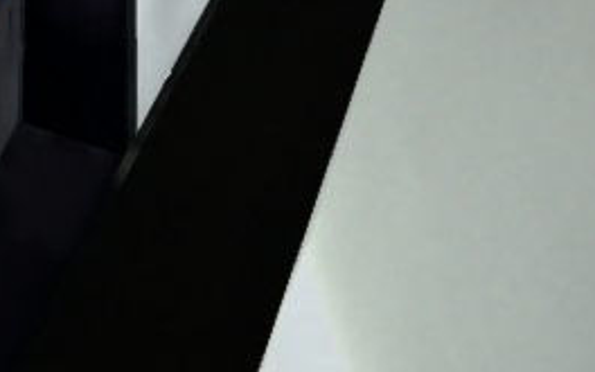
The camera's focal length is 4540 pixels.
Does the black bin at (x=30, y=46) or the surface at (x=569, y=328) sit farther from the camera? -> the black bin at (x=30, y=46)
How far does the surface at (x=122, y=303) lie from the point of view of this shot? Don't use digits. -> four hundred twenty-nine centimetres
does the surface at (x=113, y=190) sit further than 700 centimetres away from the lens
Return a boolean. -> false
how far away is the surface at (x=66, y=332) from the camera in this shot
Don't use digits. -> four hundred thirty-one centimetres
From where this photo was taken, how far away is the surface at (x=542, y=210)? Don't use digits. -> three hundred seven centimetres
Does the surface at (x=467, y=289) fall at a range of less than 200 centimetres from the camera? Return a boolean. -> false
